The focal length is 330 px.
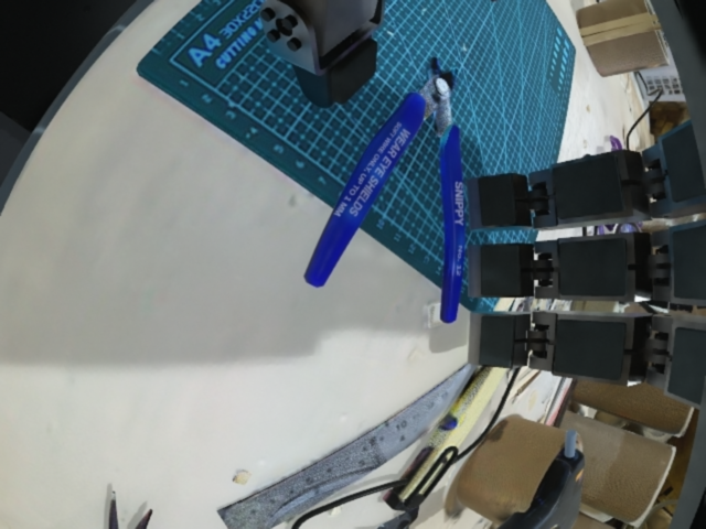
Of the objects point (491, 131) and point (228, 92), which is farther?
point (491, 131)

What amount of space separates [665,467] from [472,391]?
22.5 cm

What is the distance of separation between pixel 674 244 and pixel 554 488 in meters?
0.159

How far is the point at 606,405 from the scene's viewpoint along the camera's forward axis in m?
0.244

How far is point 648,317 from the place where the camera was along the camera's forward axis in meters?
0.091

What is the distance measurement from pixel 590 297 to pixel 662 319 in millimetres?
32

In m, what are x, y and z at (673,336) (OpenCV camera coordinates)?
(0.107, 0.024, 0.073)

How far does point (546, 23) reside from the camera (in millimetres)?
208

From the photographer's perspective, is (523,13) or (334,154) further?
(523,13)

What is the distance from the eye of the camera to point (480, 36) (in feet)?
0.528

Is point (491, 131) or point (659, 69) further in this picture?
point (659, 69)

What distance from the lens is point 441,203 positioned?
152mm

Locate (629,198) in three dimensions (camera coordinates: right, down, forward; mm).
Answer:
(103, -25, 94)

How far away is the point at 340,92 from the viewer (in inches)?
3.91

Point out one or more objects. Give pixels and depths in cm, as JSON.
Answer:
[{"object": "short cardboard tube", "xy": [510, 490], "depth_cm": 15.6}, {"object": "yellow utility knife", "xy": [424, 470], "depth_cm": 15.4}, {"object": "blue flush cutters", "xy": [346, 226], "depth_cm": 12.0}, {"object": "steel ruler", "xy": [285, 506], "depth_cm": 12.5}]

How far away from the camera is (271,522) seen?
0.399 ft

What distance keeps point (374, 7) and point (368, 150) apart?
0.055 meters

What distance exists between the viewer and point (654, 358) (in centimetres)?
8.6
